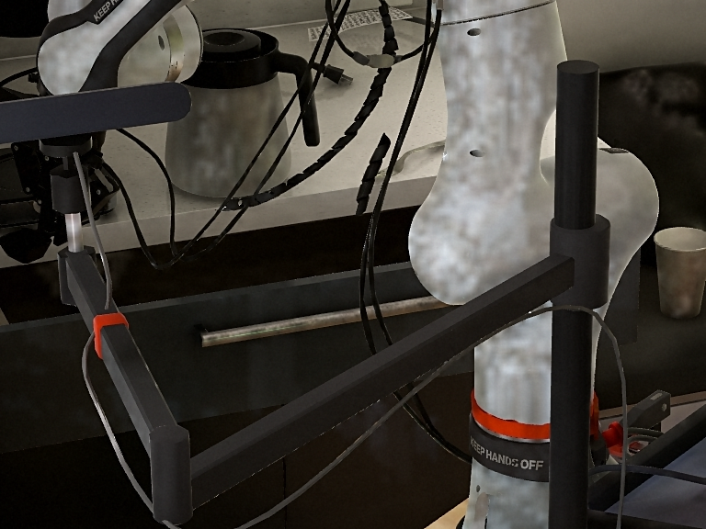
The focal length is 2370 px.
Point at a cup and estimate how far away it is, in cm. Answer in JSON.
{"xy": [687, 243], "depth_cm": 347.5}
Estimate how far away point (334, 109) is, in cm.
315.9
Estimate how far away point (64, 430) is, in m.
2.706
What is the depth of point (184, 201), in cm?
286.8
